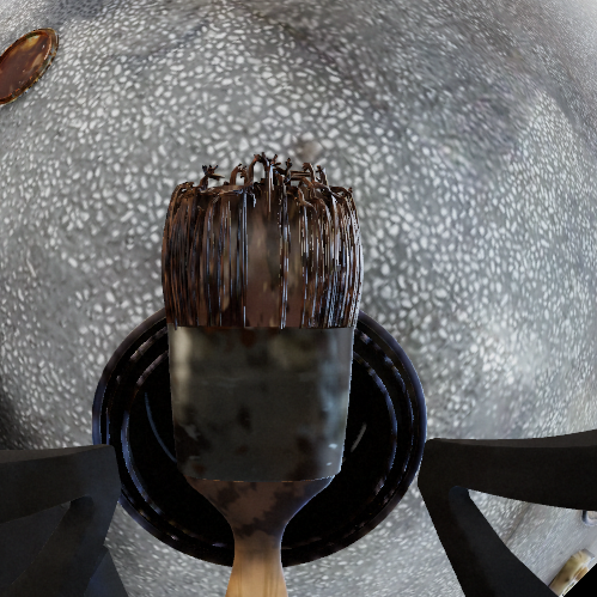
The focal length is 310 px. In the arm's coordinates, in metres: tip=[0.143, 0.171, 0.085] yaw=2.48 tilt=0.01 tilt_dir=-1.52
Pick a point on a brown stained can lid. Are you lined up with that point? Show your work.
Brown stained can lid: at (11, 72)
Going straight down, the gripper lands at: (271, 464)
Gap right in the picture ~ -0.271 m
Gap up in the picture ~ 0.265 m
Picture right, in the arm's axes = (cos(yaw), sin(yaw)) = (cos(2.48), sin(2.48)) = (-0.789, 0.614)
Picture up, in the arm's axes = (-sin(yaw), cos(yaw)) = (-0.614, -0.789)
Move = gap right * picture right + gap up * picture up = -0.271 * (-0.789, 0.614) + 0.265 * (-0.614, -0.789) = (0.051, -0.375) m
New position = tip + move = (0.143, 0.171) + (0.051, -0.375) = (0.194, -0.204) m
Length of the move = sqrt(0.051**2 + (-0.375)**2) = 0.378 m
Lined up (within 0.02 m)? 0.378 >= 0.02, so no
